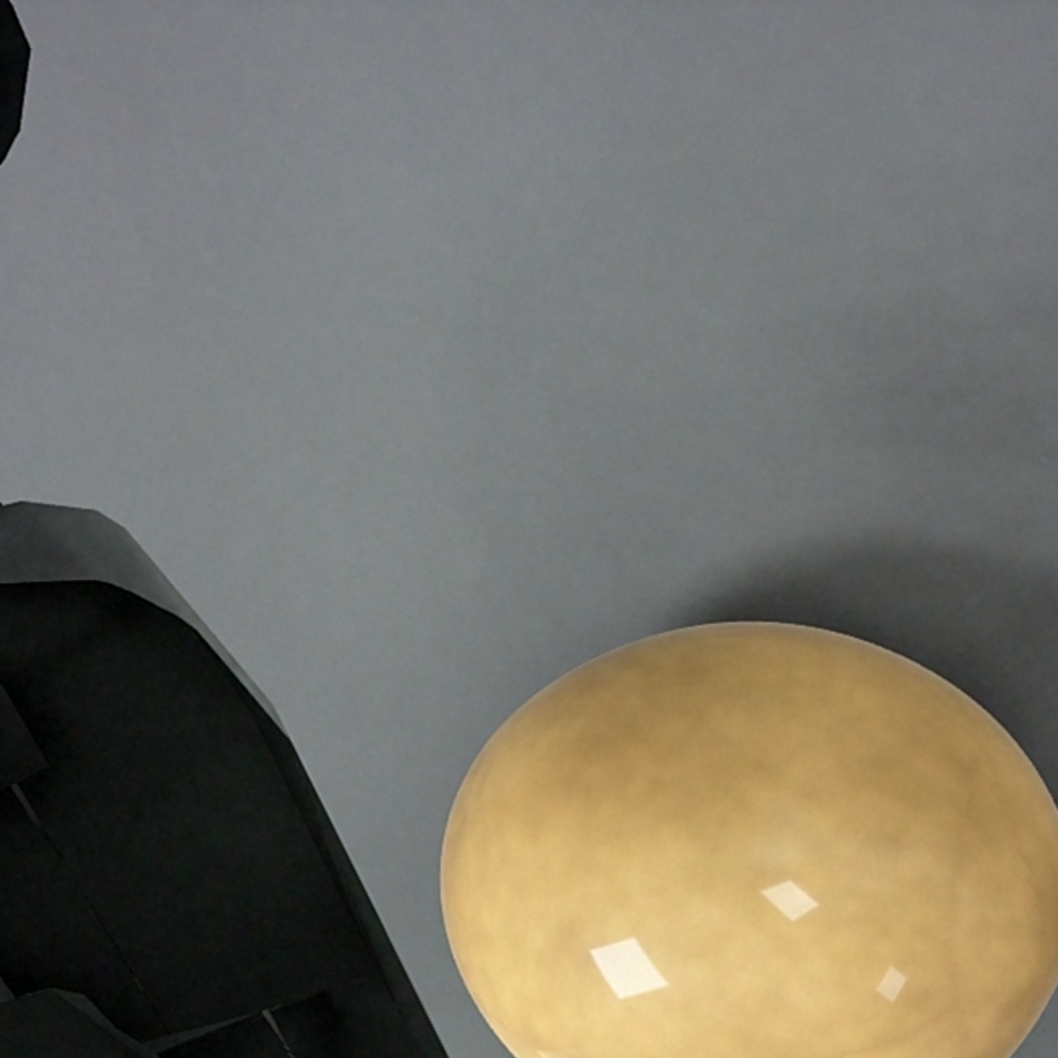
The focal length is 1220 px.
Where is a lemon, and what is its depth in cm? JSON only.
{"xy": [742, 966], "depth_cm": 12.4}
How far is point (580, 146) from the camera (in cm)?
15.4
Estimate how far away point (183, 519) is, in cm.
23.2
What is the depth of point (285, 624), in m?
0.233
